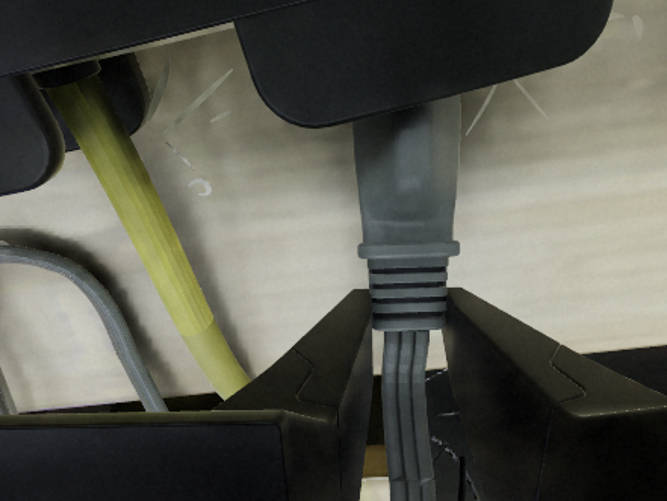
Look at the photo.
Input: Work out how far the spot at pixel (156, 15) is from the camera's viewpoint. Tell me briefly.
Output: Approximately 7.2 cm.
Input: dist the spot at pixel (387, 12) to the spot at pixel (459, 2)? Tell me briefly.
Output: I'd say 1.2 cm.
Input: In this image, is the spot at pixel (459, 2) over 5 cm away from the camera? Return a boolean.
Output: True
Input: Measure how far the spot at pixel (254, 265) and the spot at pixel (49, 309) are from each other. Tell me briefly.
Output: I'd say 6.7 cm.
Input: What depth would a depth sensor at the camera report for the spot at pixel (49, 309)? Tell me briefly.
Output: Looks like 15.5 cm.
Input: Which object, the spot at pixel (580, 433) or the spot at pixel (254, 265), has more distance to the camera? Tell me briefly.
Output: the spot at pixel (254, 265)
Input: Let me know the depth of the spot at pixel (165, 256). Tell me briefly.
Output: The depth is 12.1 cm.
